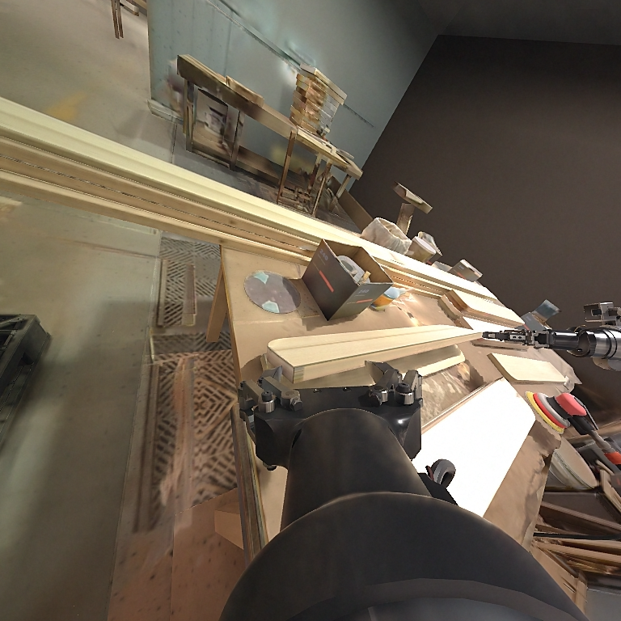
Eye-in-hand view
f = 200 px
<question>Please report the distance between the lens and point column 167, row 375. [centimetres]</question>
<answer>It's roughly 86.6 cm from the lens.</answer>
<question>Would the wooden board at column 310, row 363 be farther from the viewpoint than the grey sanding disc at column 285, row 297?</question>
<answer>no</answer>
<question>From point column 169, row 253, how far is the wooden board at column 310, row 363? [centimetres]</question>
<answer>They're about 149.3 cm apart.</answer>
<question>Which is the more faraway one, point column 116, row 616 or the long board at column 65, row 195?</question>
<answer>Point column 116, row 616 is farther.</answer>
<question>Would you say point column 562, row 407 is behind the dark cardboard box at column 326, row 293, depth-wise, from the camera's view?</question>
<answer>yes</answer>
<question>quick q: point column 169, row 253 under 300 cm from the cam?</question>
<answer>yes</answer>
